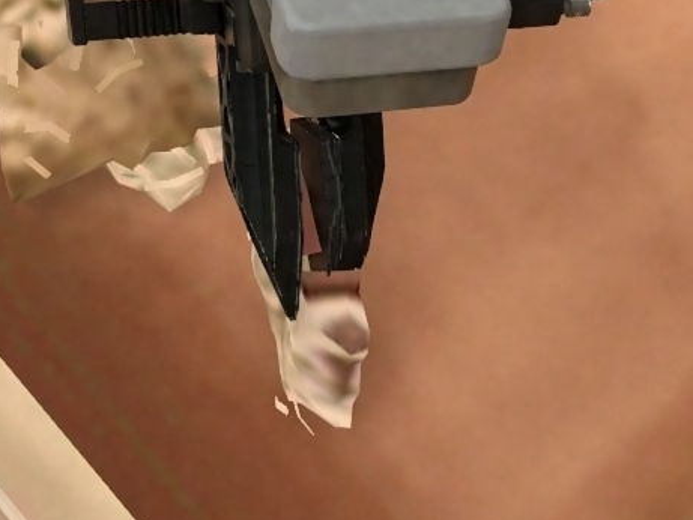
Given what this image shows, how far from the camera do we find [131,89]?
416 mm

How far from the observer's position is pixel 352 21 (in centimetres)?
28.1

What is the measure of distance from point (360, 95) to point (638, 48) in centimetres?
20.6

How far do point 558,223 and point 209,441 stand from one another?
12.8cm

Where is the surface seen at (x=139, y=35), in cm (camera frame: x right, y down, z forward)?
(-5.2, -5.6, 36.8)

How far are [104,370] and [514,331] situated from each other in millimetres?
123

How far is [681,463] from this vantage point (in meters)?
0.44

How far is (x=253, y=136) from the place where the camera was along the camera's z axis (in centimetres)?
36.9

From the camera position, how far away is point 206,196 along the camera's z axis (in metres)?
0.44

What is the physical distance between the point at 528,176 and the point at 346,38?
7.33 inches

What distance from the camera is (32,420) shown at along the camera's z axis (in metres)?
0.34

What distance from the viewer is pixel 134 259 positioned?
0.43m

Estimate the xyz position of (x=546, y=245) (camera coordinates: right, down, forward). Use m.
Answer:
(0.062, -0.004, 0.453)

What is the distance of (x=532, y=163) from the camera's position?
46.0 cm

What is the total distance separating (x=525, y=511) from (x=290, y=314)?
0.10 m

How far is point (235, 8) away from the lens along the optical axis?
344mm

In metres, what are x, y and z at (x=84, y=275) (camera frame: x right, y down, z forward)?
(-0.075, 0.004, 0.424)
